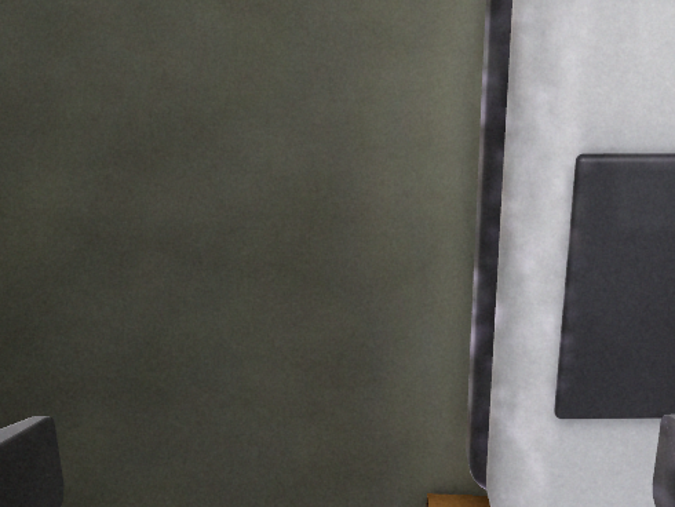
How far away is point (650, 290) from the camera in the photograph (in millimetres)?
597

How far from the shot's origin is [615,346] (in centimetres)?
61.5

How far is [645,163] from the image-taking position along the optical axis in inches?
22.15

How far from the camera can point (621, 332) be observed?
2.002 feet

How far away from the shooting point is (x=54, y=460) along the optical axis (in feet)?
0.435

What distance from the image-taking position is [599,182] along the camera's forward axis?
56.8 centimetres

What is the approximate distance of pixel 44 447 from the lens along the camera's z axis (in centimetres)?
12.9

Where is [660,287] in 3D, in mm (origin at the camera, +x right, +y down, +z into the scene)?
(221, 23, 596)

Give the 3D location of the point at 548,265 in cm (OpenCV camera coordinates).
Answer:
(14.6, 0.8, 60.3)

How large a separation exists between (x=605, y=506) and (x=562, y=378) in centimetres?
12.4

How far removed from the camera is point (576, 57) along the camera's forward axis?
0.545 metres

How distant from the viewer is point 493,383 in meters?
0.684

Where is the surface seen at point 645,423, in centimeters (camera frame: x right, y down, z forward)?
(22.7, 12.5, 64.7)
